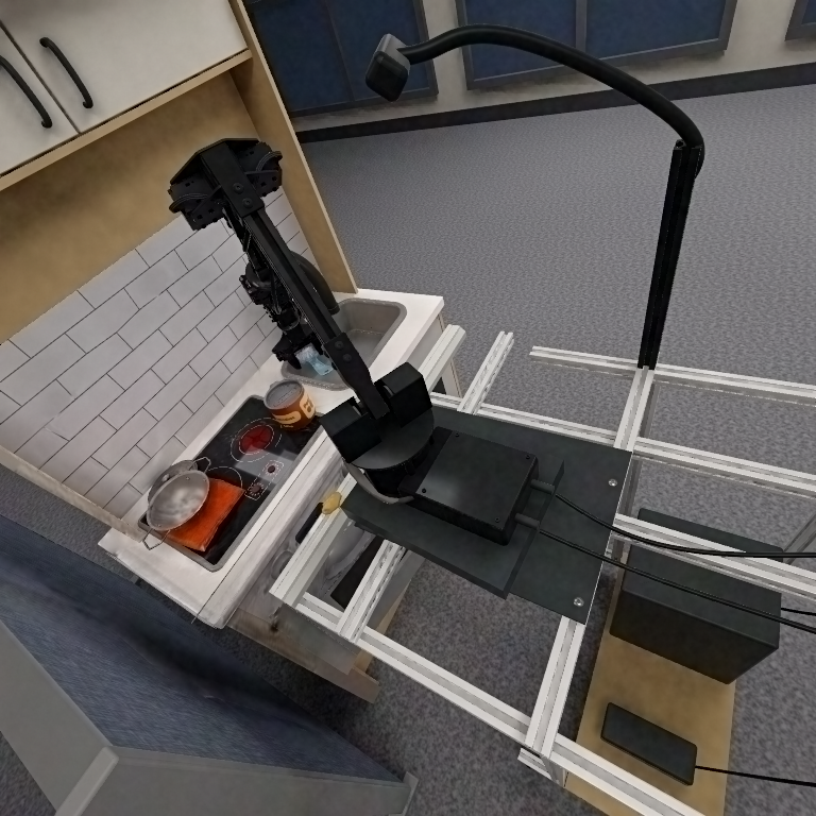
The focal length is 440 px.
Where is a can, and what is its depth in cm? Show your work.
Pixel: (299, 414)
Edge pixels: (278, 422), (312, 401)
Size in the image = √((312 - 278)² + (422 - 401)²) = 40 px
True size ≈ 6.3 cm
Distance from the camera = focal length × true size / size in the image = 440 × 6.3 / 40 = 69.3 cm
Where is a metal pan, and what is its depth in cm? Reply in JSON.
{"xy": [171, 504], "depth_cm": 66.3}
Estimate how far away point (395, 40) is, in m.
0.35
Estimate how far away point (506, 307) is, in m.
1.81
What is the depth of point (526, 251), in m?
2.04
